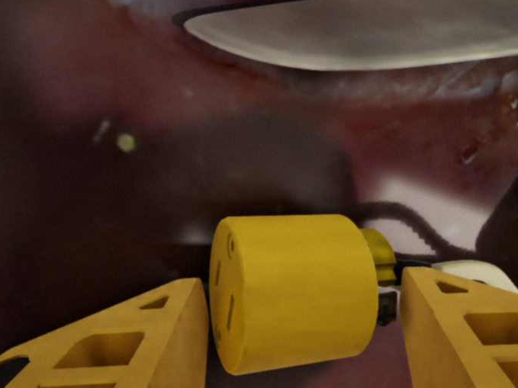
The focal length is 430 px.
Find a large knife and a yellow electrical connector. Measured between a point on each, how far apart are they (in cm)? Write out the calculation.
Large knife: at (288, 41), depth ≈ 9.3 cm
Yellow electrical connector: at (337, 266), depth ≈ 8.4 cm
Offset across the image ≈ 4.7 cm
Depth offset = 9.3 - 8.4 = 0.9 cm
Straight-line distance = √(offset across the image² + depth offset²) = √(4.7² + 0.9²) = 4.8 cm
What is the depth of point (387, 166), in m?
0.122
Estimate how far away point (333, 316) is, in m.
0.082
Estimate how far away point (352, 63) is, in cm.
9.3
